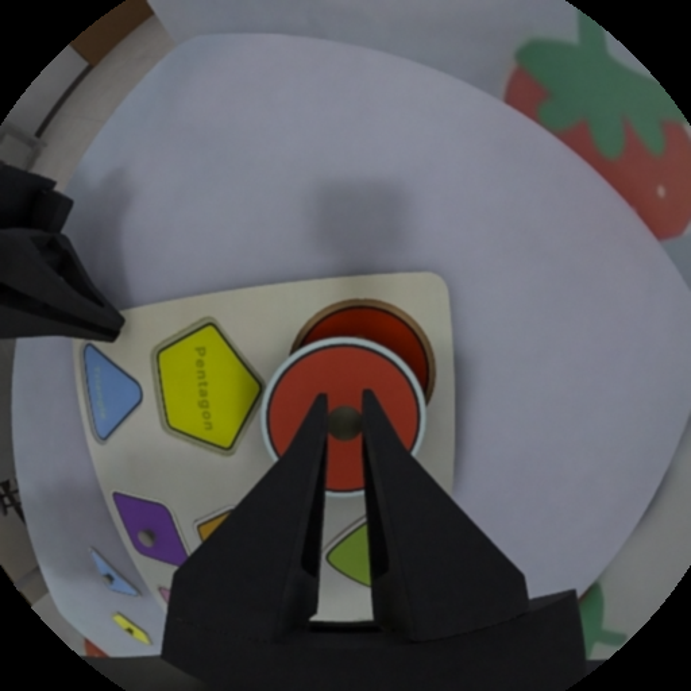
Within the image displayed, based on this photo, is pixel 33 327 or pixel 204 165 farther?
pixel 204 165

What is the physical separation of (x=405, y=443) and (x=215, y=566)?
0.09 m

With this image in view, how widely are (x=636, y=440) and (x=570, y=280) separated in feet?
0.46

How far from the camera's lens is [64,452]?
0.14 metres

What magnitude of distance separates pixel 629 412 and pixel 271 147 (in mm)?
284

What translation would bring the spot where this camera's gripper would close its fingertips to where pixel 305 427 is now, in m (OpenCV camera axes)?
(-0.011, 0.002, -0.025)

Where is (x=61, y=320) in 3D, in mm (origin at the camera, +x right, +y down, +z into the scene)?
(-137, -12, 86)

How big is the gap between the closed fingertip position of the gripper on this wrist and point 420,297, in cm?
5.6

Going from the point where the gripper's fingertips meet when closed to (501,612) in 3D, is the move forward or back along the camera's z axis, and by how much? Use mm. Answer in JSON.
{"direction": "back", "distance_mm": 78}

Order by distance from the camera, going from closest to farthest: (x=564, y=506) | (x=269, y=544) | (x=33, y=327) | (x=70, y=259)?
(x=269, y=544)
(x=33, y=327)
(x=70, y=259)
(x=564, y=506)

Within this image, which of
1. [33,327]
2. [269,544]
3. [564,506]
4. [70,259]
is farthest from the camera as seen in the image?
[564,506]

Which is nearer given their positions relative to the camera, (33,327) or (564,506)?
(33,327)

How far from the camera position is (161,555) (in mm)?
130

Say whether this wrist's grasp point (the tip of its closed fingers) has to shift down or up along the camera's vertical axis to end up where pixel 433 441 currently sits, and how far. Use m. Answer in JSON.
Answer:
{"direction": "down", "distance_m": 0.024}

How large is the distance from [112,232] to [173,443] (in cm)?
14.0

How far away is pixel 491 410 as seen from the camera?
125 millimetres

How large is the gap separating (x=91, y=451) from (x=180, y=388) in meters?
0.11

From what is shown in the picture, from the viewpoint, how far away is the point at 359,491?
0.10 m

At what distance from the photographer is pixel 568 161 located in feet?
0.39

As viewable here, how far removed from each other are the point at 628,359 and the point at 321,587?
0.24 m

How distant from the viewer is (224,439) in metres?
0.13

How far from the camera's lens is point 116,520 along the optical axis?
131 millimetres

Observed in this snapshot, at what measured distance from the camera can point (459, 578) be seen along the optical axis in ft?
0.10

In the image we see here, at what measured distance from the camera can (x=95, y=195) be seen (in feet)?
0.42

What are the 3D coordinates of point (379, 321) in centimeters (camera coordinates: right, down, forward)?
(1.5, -1.0, 12.3)

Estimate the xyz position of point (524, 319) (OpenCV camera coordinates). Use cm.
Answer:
(9.1, -1.3, 12.3)
